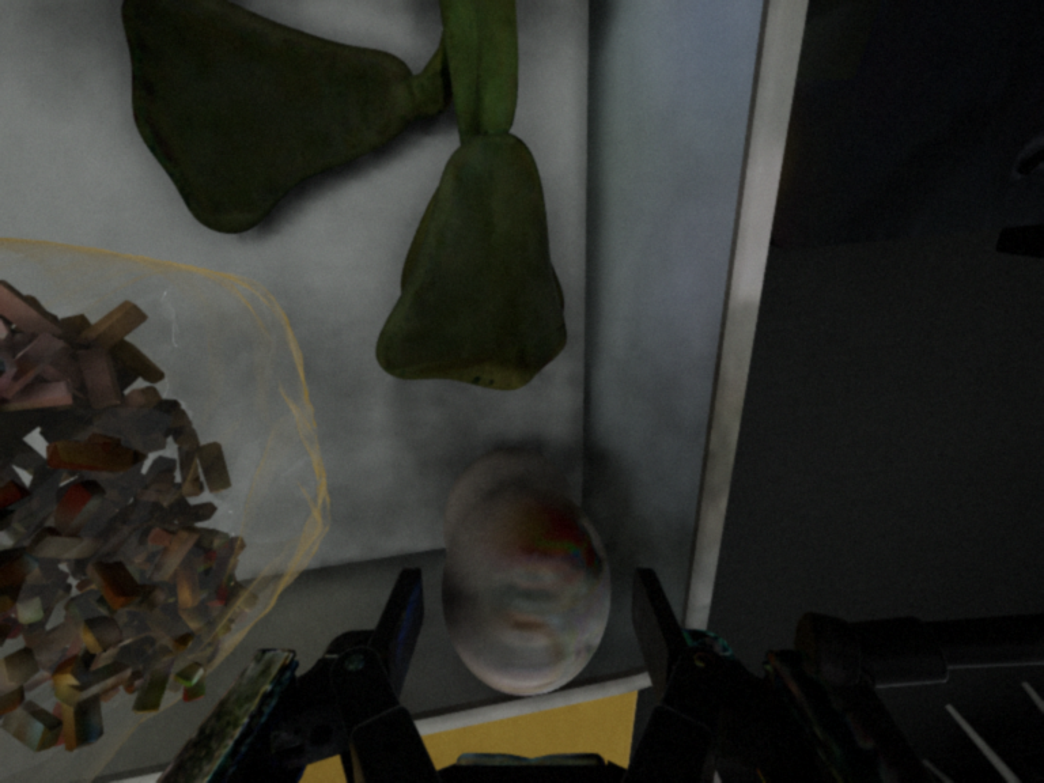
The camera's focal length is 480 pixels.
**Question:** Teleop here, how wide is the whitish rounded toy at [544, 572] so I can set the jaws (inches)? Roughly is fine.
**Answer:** 2 in

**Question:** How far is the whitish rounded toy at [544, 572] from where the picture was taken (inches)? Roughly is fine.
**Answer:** 6 in

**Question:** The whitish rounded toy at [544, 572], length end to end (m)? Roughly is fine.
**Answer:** 0.09 m

